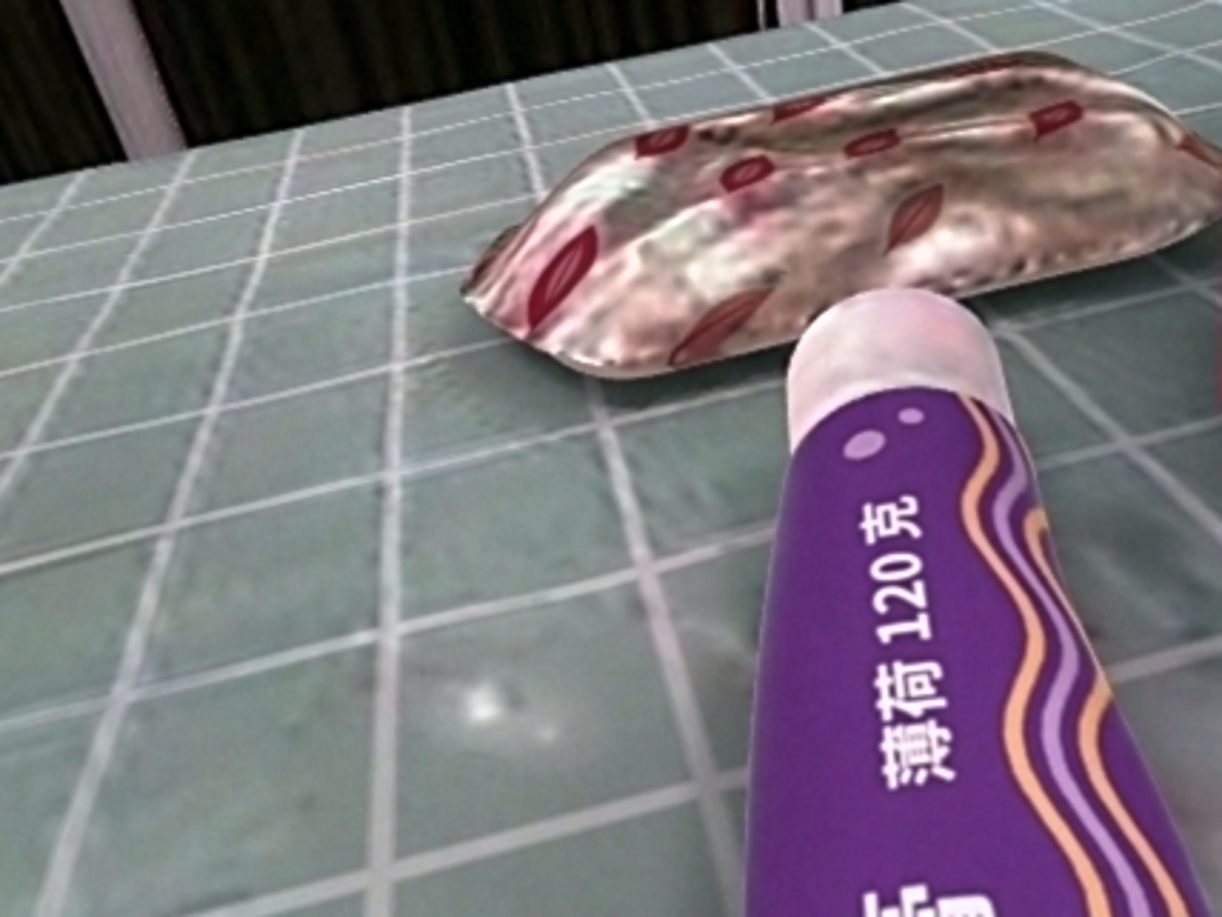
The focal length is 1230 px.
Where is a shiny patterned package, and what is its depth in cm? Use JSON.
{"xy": [718, 261], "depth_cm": 22.5}
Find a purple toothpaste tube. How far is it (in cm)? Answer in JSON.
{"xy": [1020, 898], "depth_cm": 10.2}
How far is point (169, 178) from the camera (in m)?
0.431
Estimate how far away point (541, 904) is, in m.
0.137
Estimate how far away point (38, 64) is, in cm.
85.9
